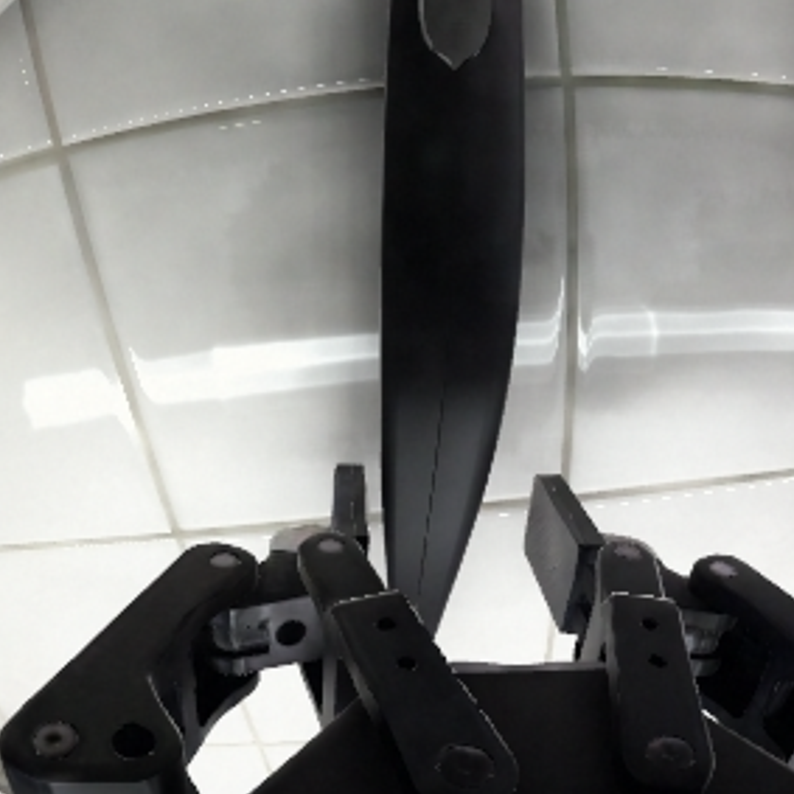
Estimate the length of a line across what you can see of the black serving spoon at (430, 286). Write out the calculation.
True span ≈ 2.7 cm
Edges: (379, 285), (521, 288)
Span in pixels = √((521 − 379)² + (288 − 285)²) = 142 px
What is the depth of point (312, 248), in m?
0.152
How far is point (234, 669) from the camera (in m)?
0.121
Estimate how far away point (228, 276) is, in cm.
15.6
